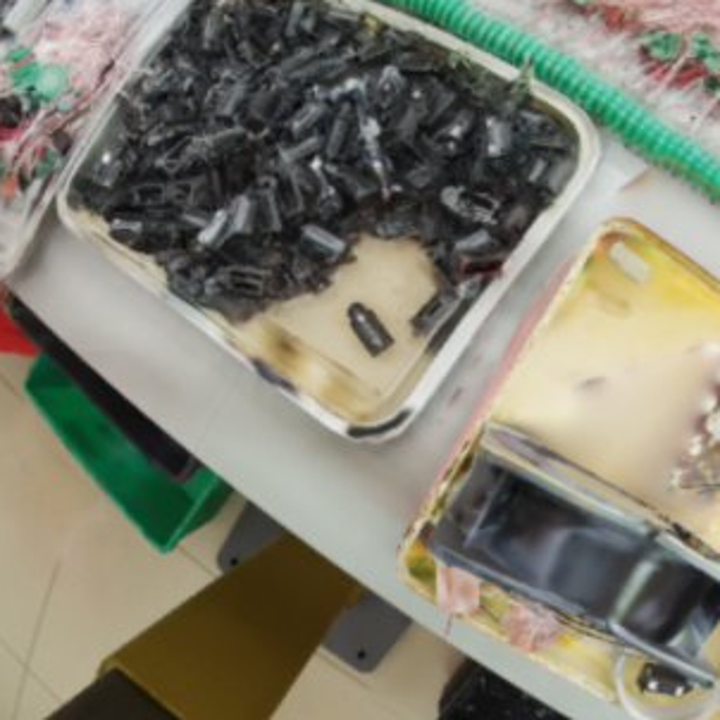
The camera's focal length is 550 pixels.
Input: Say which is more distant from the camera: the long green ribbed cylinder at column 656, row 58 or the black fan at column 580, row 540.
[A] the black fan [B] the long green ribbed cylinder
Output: B
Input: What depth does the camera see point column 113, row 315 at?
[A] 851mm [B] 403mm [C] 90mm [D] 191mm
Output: B
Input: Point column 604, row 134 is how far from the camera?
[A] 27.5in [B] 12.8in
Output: B
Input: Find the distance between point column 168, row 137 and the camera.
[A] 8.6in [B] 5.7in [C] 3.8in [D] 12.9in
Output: D
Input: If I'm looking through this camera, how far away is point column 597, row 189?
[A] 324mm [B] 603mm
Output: A
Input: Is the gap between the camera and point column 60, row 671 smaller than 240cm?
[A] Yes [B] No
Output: A
